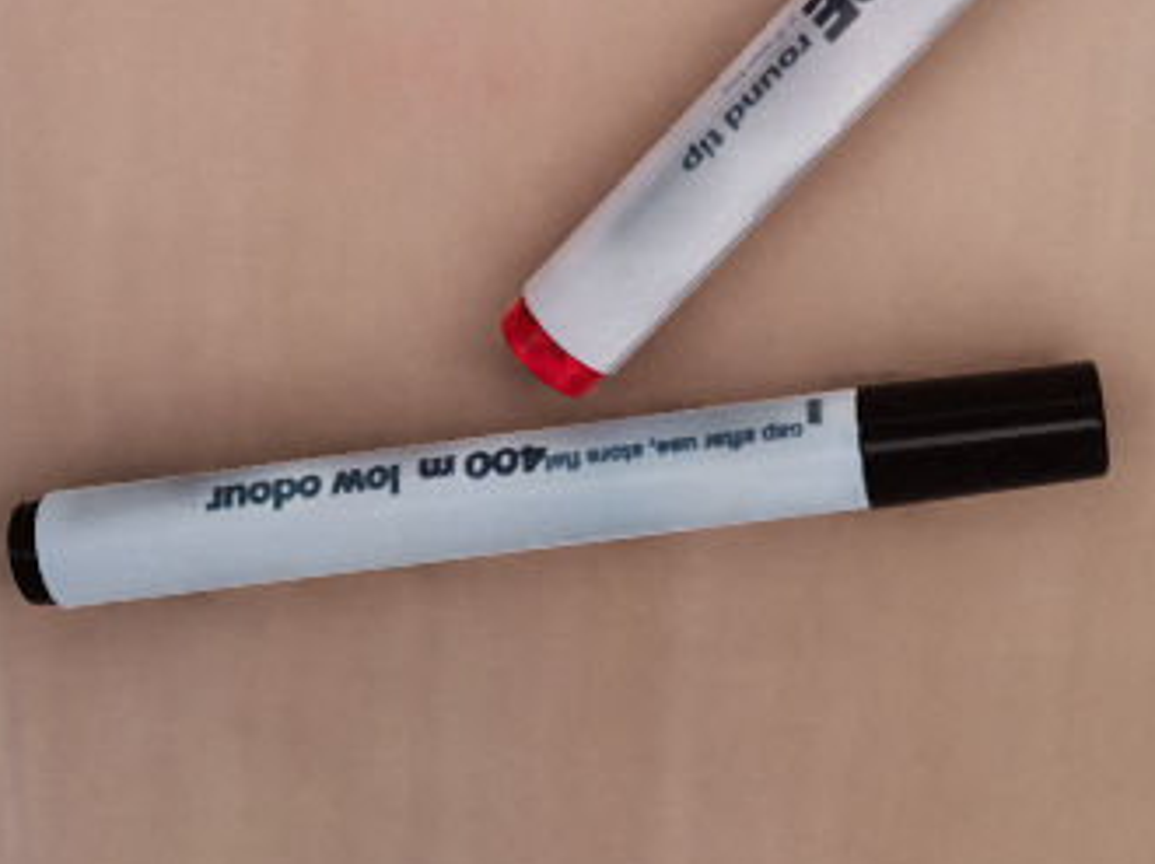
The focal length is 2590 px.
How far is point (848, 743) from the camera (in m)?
0.37
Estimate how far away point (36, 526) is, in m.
0.34
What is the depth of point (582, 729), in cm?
36.7
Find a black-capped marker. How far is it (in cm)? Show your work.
Position in the image: (456, 480)
Endpoints: (7, 554), (860, 448)
Size in pixels = sqrt((860 - 7)^2 + (554 - 448)^2) = 860 px
Actual size: about 11.3 cm
Depth = focal length * actual size / size in pixels = 2590 * 11.3 / 860 = 34.0 cm
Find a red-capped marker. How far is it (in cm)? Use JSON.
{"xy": [565, 306], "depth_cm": 32.4}
